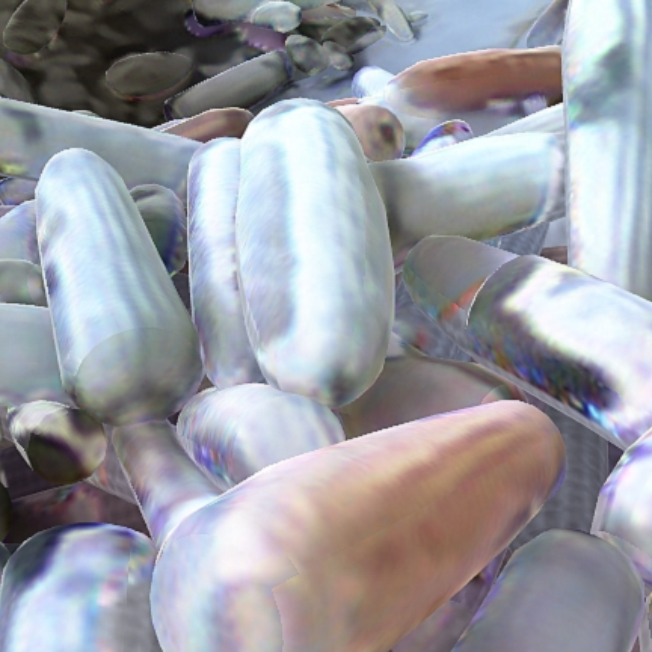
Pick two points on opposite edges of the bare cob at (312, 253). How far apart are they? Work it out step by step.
Physical size: about 4.9 cm
Edge pixels: (237, 263), (390, 244)
Apparent size = sqrt((390 - 237)^2 + (263 - 244)^2) = 154 px
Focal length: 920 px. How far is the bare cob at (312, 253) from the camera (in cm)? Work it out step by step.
Distance from the camera = focal length * physical size / apparent size = 920 * 4.9 / 154 = 29.3 cm
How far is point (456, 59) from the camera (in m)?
0.593
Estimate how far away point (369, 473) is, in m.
0.171
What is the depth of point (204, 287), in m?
0.303
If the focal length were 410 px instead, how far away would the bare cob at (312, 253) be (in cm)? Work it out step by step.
Distance from the camera = focal length * physical size / apparent size = 410 * 4.9 / 154 = 13.0 cm
